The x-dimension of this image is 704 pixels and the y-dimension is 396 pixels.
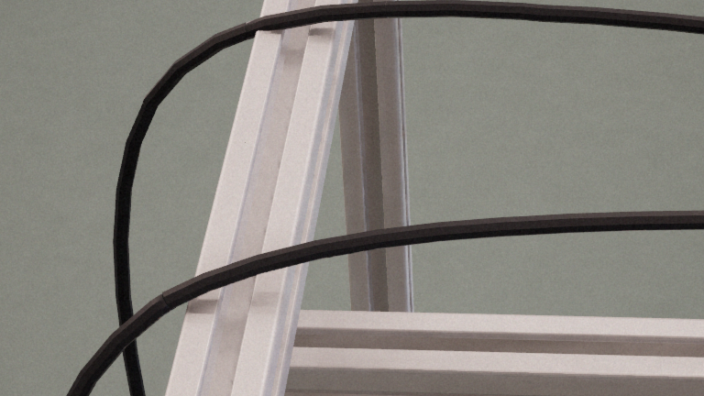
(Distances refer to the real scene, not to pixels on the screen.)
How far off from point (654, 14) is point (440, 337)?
99mm

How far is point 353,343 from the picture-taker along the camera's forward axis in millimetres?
503

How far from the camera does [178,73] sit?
1.892 feet

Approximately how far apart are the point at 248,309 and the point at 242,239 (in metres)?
0.03

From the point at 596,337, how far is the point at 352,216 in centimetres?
27.7

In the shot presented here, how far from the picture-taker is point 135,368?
64.2cm

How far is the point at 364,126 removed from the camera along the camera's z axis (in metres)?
0.75

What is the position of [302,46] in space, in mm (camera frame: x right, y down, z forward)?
(-12, -37, 568)

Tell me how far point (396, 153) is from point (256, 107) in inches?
8.51

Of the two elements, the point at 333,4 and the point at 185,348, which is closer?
the point at 185,348

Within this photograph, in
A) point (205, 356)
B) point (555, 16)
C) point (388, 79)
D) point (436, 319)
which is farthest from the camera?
point (388, 79)

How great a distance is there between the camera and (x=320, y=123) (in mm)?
533

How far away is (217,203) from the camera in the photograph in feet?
1.66

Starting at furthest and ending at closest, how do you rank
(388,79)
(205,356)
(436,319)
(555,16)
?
(388,79) > (555,16) > (436,319) > (205,356)

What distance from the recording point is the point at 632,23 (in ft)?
1.77

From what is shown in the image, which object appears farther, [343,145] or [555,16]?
[343,145]

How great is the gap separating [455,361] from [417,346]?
0.01 metres

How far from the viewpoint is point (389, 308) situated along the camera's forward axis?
0.79 m

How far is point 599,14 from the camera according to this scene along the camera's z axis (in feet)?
1.78

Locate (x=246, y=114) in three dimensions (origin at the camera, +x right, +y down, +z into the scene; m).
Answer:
(-0.025, -0.019, 0.534)

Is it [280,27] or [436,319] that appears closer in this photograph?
[436,319]

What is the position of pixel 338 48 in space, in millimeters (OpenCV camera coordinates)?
(-3, -38, 580)

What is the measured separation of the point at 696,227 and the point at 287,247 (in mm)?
85
